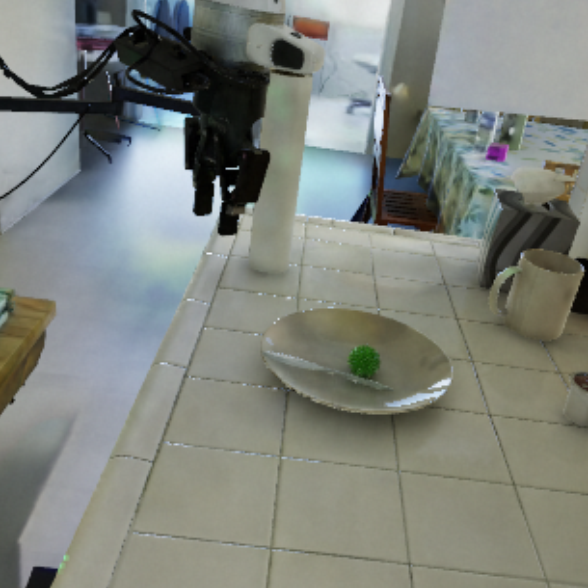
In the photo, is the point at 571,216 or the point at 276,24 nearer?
the point at 276,24

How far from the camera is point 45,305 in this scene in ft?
3.754

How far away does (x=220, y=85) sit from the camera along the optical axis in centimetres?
66.5

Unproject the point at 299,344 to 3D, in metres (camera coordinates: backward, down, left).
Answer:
(-0.801, 0.060, -0.008)

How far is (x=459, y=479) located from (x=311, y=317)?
0.283 metres

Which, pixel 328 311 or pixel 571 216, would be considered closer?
pixel 328 311

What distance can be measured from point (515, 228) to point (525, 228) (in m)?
0.014

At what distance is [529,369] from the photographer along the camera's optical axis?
835 millimetres

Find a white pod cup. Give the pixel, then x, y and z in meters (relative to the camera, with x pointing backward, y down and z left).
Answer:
(579, 401), at (-0.724, 0.117, -0.310)

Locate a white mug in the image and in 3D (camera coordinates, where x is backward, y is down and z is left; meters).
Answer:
[534,274], at (-0.876, -0.024, -0.314)

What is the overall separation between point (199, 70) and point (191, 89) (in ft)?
0.165

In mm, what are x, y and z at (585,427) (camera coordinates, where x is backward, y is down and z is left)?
(-736, 147, -322)

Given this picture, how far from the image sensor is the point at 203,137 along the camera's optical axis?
725 millimetres

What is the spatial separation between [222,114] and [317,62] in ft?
0.342

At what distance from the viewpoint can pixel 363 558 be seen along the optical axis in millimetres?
535

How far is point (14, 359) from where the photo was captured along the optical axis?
1011 mm

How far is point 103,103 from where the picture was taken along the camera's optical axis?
1238mm

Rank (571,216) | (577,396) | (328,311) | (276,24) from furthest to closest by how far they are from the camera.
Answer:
(571,216)
(328,311)
(577,396)
(276,24)

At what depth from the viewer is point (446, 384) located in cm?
72.6
